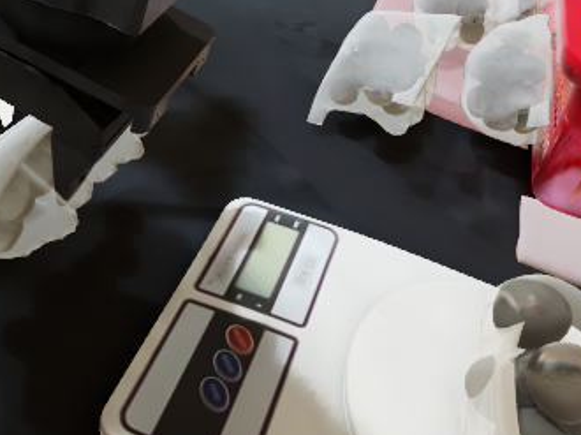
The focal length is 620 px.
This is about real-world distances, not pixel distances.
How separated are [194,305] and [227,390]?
0.048 metres

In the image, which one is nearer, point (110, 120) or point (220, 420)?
point (110, 120)

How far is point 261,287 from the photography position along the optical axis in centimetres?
31.3

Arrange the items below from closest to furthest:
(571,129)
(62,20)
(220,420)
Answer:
1. (62,20)
2. (220,420)
3. (571,129)

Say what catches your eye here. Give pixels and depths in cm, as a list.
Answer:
- filled bag [490,88]: 45.5 cm
- red basket [571,173]: 41.7 cm
- translucent plastic bag [490,425]: 24.8 cm

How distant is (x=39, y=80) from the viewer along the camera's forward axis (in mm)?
206

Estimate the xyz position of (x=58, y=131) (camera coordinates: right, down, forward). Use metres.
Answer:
(-0.084, -0.031, 0.214)

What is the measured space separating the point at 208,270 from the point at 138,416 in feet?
0.283

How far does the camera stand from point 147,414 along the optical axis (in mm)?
255

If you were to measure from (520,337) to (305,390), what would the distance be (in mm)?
93

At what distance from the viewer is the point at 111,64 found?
20.6 cm

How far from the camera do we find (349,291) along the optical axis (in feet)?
1.053

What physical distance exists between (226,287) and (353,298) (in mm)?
63

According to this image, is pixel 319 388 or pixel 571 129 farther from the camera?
pixel 571 129

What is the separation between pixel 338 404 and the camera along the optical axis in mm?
276

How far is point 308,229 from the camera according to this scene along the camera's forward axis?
1.143ft

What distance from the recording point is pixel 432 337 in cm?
30.2

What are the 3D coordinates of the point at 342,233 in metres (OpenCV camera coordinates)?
(0.027, 0.008, 0.351)
